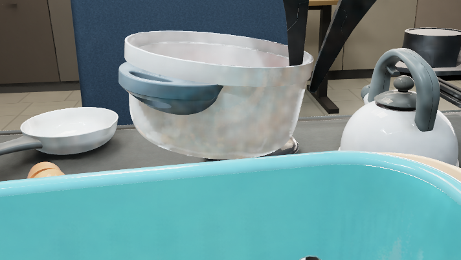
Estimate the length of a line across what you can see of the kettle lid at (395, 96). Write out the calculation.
Physical size ≈ 3.4 cm
Opposite edges: (395, 78), (395, 110)
Apparent size = 110 − 78 = 32 px
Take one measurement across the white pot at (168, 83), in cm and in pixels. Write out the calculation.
Physical size ≈ 10.5 cm
Opposite edges: (118, 82), (300, 108)
Apparent size = √((300 − 118)² + (108 − 82)²) = 184 px
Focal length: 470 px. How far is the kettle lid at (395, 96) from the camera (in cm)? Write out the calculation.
Depth = focal length × physical size / apparent size = 470 × 3.4 / 32 = 49.9 cm
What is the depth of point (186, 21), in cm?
106.3
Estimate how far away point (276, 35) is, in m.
1.08
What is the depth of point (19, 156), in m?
0.56
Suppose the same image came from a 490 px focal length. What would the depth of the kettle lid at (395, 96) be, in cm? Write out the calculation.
Depth = focal length × physical size / apparent size = 490 × 3.4 / 32 = 52.1 cm
